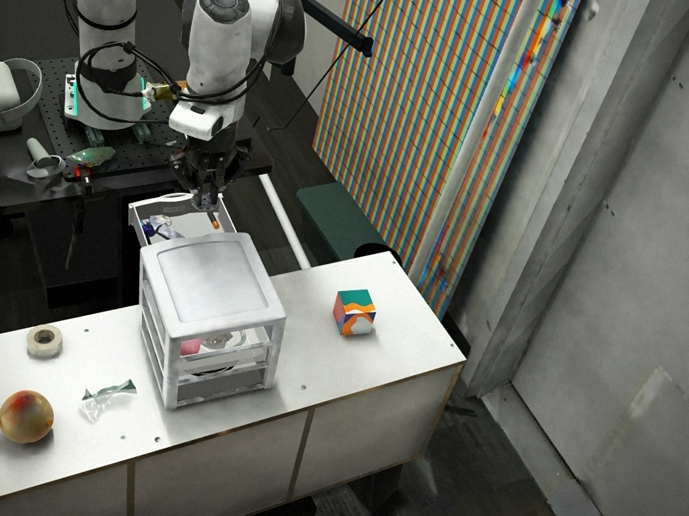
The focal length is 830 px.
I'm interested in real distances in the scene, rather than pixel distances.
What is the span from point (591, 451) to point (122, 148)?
4.713ft

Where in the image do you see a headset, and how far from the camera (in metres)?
[11, 99], 1.746 metres

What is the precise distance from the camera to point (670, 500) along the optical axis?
198.1 cm

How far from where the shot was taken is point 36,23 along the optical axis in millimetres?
2141

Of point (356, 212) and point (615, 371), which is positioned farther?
point (356, 212)

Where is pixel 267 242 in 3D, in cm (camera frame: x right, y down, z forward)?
(-26.7, -5.5, 285.6)

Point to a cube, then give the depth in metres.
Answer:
(354, 320), 1.449 metres

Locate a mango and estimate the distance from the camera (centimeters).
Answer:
(31, 422), 116.9 centimeters

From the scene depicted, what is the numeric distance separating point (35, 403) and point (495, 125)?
1357 mm

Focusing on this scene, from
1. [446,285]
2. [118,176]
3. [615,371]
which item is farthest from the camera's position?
[446,285]

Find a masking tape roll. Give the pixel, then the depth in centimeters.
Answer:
(50, 345), 131.5 centimeters

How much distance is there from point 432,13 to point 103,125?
97.5 centimetres

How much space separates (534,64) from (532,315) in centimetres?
71.3

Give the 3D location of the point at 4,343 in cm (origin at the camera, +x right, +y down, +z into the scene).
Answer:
(-54.6, 13.8, 132.6)

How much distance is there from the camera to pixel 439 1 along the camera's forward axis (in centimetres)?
221.6

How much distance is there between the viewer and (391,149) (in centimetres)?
254.3

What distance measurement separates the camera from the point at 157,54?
2.131 metres

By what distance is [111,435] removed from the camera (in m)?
1.240

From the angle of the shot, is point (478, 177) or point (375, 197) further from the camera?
point (375, 197)

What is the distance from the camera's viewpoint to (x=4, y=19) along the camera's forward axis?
212.8 centimetres

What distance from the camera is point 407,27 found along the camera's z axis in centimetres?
236.5

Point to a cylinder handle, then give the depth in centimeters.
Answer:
(42, 154), 171.5 centimeters
